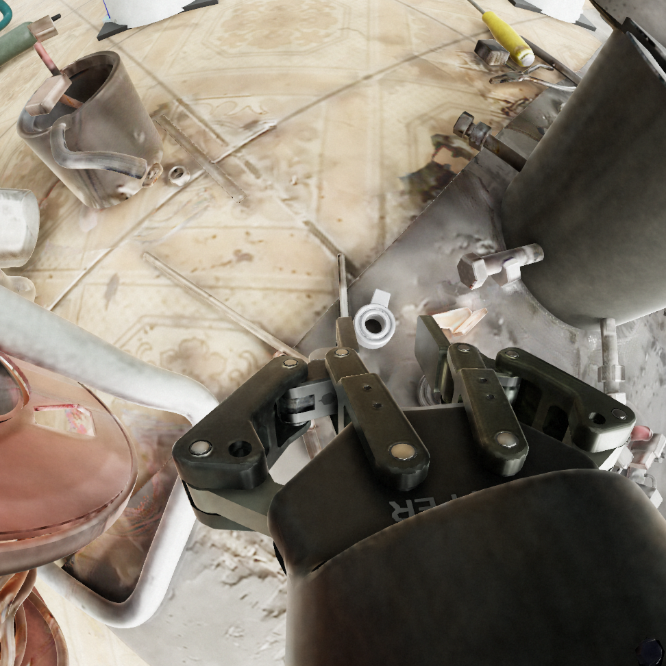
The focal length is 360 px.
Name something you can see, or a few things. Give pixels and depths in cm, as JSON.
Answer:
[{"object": "long thin metal rod", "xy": [226, 310], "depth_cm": 20.3}, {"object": "cream angled bracket", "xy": [457, 321], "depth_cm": 20.5}, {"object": "dark grey cylinder", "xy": [570, 242], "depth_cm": 15.5}]

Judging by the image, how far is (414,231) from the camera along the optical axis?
0.221 meters

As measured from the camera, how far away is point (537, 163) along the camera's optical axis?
0.168 m

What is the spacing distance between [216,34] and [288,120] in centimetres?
18.2

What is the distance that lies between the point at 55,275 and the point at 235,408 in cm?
23.8

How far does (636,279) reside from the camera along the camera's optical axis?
0.432 feet

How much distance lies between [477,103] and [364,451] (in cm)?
31.9

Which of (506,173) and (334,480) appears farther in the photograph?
(506,173)

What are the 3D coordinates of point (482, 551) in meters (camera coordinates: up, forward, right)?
(-0.024, 0.032, 0.016)

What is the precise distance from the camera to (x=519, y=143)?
0.242 metres

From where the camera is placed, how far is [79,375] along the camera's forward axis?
99 mm

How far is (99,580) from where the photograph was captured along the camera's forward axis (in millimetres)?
168

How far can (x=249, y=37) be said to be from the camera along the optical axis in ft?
0.909

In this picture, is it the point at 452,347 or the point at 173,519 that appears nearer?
the point at 452,347

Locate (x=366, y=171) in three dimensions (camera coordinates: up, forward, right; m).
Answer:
(0.115, 0.238, 0.024)

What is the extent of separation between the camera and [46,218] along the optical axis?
0.232 meters

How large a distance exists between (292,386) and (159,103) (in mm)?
303

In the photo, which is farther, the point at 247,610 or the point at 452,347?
the point at 247,610
